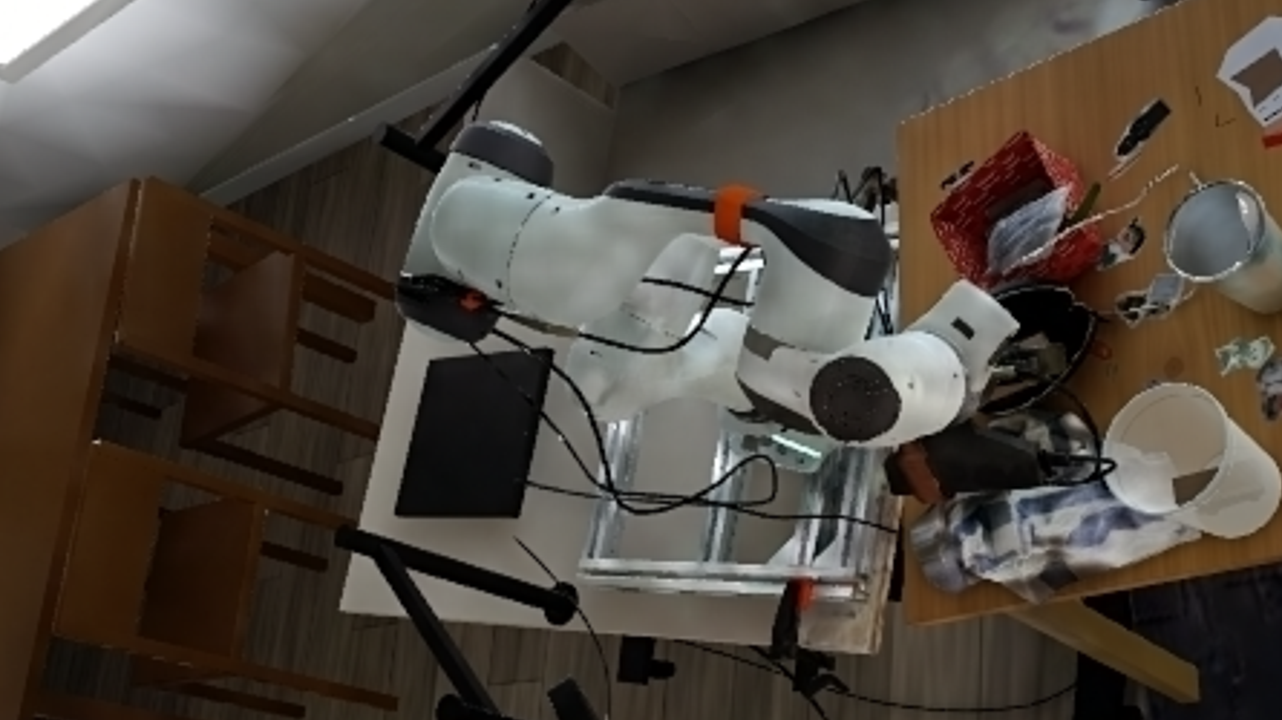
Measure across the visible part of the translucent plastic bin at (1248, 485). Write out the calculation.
True span ≈ 16.0 cm
Edges: (1123, 406), (1250, 532)
Span in pixels = √((1250 − 1123)² + (532 − 406)²) = 179 px
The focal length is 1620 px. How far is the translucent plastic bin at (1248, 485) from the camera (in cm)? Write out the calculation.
Distance = focal length × true span ÷ span in pixels = 1620 × 16.0 ÷ 179 = 144.8 cm
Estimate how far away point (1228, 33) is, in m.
1.601
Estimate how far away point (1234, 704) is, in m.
1.961
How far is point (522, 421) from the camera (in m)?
2.552
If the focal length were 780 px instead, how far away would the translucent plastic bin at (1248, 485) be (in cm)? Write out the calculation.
Distance = focal length × true span ÷ span in pixels = 780 × 16.0 ÷ 179 = 69.7 cm
